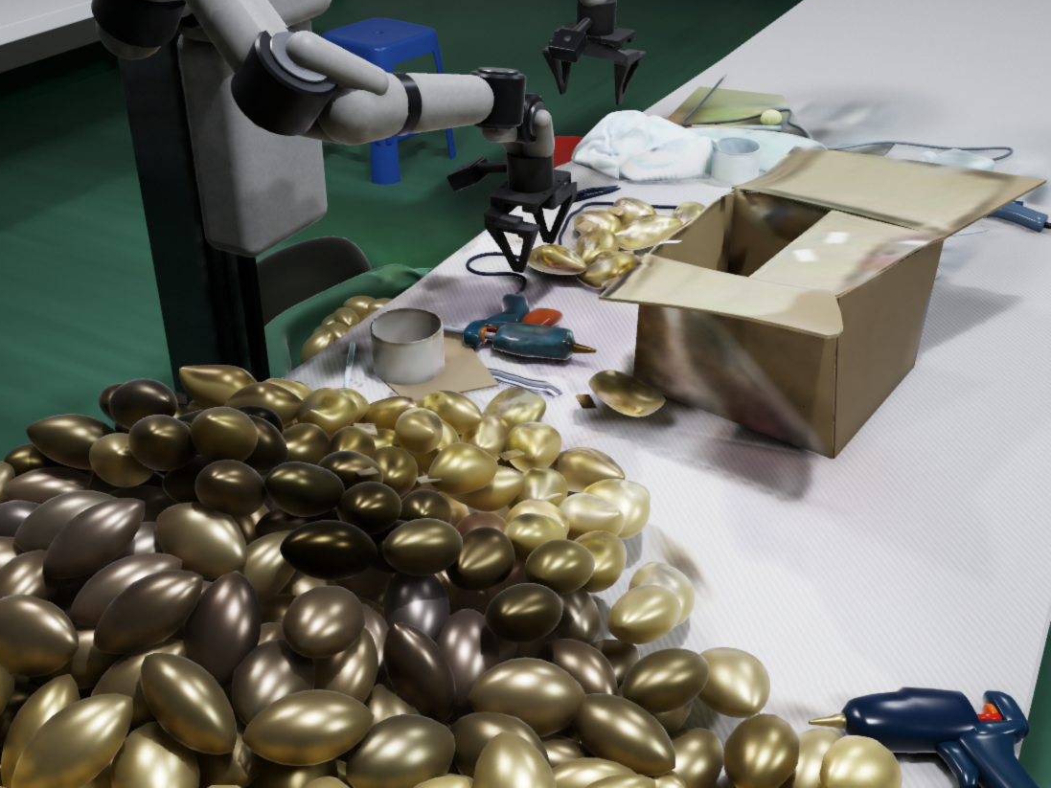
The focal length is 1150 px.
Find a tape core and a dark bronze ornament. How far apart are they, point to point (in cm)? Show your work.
Tape core: at (415, 336), depth ≈ 143.3 cm
Dark bronze ornament: at (284, 486), depth ≈ 87.7 cm
Offset across the image ≈ 14.3 cm
Depth offset = 143.3 - 87.7 = 55.6 cm
Distance = √(offset across the image² + depth offset²) = √(14.3² + 55.6²) = 57.4 cm
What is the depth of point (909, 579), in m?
1.059
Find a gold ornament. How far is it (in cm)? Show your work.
Position in the image: (476, 466)
Edge pixels: (435, 457), (488, 483)
Span in the image = √((488 - 435)² + (483 - 457)²) = 59 px
Real span ≈ 5.5 cm
Depth = focal length × real span / span in the image = 1150 × 5.5 / 59 = 107.2 cm
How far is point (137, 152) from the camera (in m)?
1.539
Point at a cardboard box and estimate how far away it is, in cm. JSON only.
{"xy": [755, 282], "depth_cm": 118.4}
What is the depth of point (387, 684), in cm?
86.1
